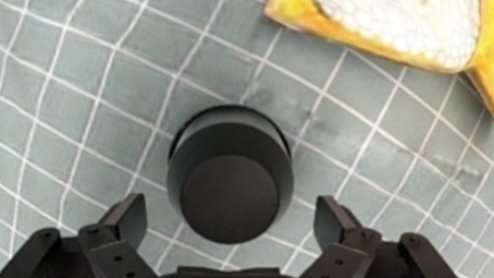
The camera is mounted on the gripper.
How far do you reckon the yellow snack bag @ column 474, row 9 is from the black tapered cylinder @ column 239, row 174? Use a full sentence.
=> The real-world distance between the yellow snack bag @ column 474, row 9 and the black tapered cylinder @ column 239, row 174 is approximately 0.185 metres.
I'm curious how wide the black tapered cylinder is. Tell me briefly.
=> Width-wise, the black tapered cylinder comes in at 0.066 metres.
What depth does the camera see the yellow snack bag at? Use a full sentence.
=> From the viewpoint of this photo, the yellow snack bag is 0.132 metres away.
